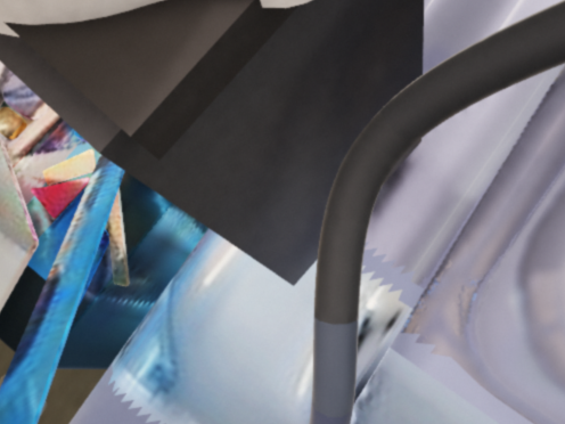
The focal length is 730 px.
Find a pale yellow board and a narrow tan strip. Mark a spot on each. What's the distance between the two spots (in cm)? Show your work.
Pale yellow board: at (86, 166), depth ≈ 66.9 cm
Narrow tan strip: at (121, 262), depth ≈ 63.8 cm
Difference in the image plane ≈ 9.4 cm
Depth difference = 66.9 - 63.8 = 3.1 cm
Straight-line distance = √(difference in the image plane² + depth difference²) = √(9.4² + 3.1²) = 9.9 cm
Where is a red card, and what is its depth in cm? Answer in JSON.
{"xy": [56, 203], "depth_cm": 66.7}
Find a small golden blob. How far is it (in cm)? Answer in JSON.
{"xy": [3, 116], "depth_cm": 66.5}
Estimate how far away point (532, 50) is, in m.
0.19
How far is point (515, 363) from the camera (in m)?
0.20
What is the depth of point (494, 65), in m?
0.20
